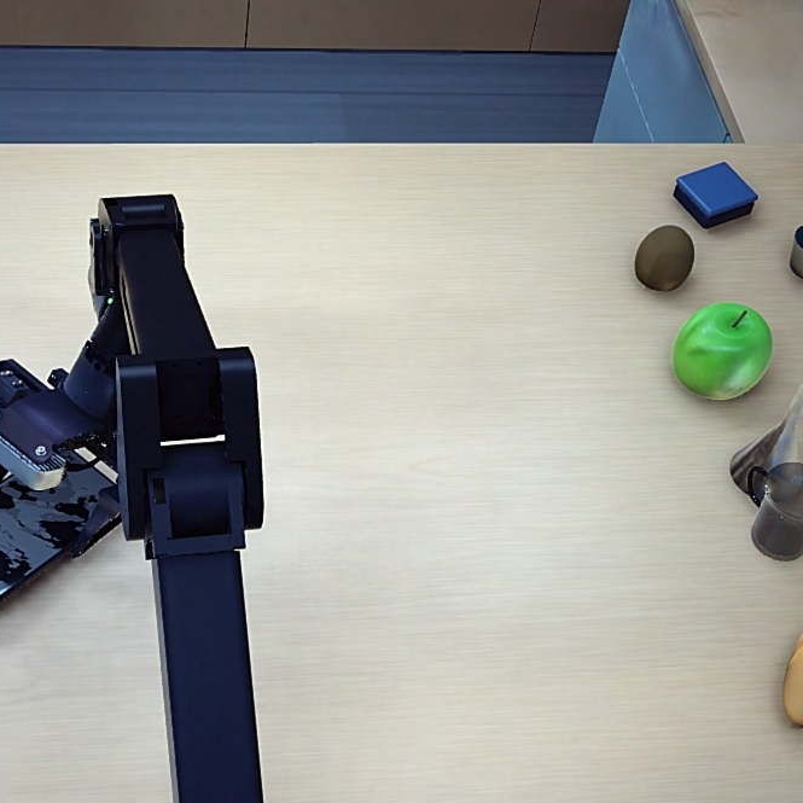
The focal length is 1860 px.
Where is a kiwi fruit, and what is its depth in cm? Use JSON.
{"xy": [662, 256], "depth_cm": 168.6}
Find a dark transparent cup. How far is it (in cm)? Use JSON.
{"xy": [784, 525], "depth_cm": 149.0}
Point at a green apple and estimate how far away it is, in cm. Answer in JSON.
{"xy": [713, 371], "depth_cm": 160.1}
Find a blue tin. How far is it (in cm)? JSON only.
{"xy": [708, 223], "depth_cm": 177.1}
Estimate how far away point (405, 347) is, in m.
1.636
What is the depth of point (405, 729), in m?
1.382
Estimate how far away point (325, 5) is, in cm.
302.6
